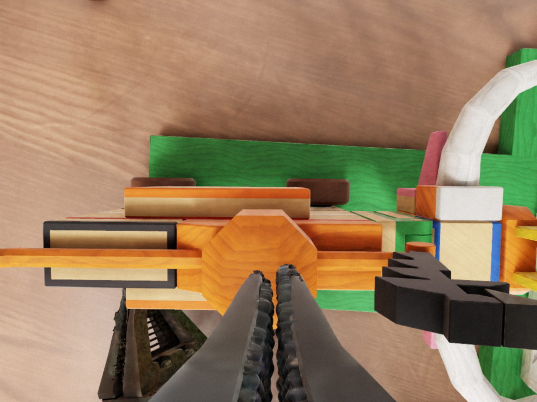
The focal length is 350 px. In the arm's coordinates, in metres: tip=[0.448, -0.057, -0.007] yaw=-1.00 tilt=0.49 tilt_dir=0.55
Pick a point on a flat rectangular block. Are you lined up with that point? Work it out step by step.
Flat rectangular block: pixel (141, 206)
Going straight down, the gripper lands at: (275, 267)
Error right in the image: about -0.069 m
Error up in the image: about 0.019 m
Image right, in the arm's axes = (cos(yaw), sin(yaw)) = (cos(-1.00), sin(-1.00)) = (0.540, -0.841)
Image up, in the arm's axes = (-sin(yaw), cos(yaw)) = (0.841, 0.540)
Move = error right * image right + error up * image up = -0.069 * (0.540, -0.841) + 0.019 * (0.841, 0.540) = (-0.021, 0.068) m
New position = tip + move = (0.448, -0.057) + (-0.021, 0.068) = (0.427, 0.011) m
Distance to move = sqrt((-0.021)^2 + 0.068^2) = 0.071 m
Lined up (within 0.02 m)? 0.071 >= 0.02, so no
